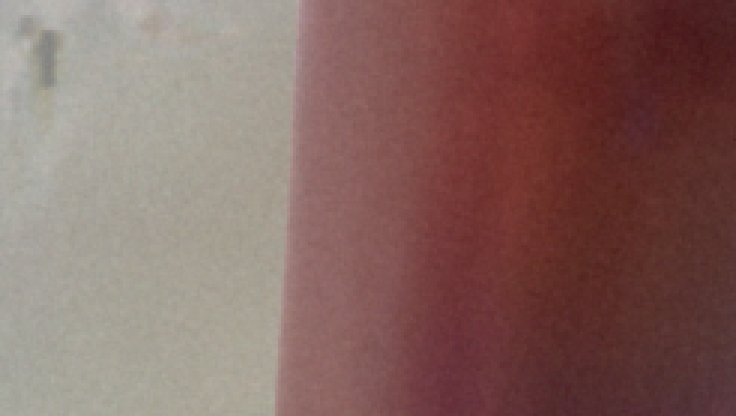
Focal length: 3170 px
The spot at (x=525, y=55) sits 299 mm from the camera.
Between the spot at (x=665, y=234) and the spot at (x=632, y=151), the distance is 12 mm.
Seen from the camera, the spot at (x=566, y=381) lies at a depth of 323 mm.
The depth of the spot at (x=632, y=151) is 302 mm.
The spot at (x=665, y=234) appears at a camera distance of 311 mm.
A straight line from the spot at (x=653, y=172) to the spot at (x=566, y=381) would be 29 mm long.
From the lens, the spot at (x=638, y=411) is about 327 mm away.
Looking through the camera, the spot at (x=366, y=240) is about 341 mm away.
